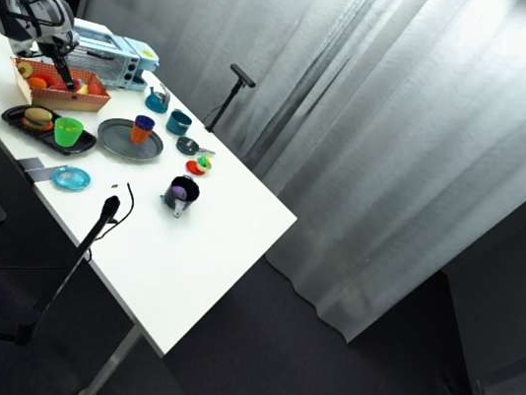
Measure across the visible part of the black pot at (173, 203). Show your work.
Actual size: about 13.7 cm
Opposite edges: (168, 206), (194, 179)
Size in pixels = sqrt((194 - 168)^2 + (206 - 179)^2) = 37 px
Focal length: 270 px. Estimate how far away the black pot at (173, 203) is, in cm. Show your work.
Distance from the camera = focal length * actual size / size in pixels = 270 * 13.7 / 37 = 100.0 cm
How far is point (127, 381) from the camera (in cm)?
117.3
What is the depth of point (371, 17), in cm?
156.5
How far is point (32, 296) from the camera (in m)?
1.194
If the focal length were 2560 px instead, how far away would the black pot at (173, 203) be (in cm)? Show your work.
Distance from the camera = focal length * actual size / size in pixels = 2560 * 13.7 / 37 = 947.9 cm
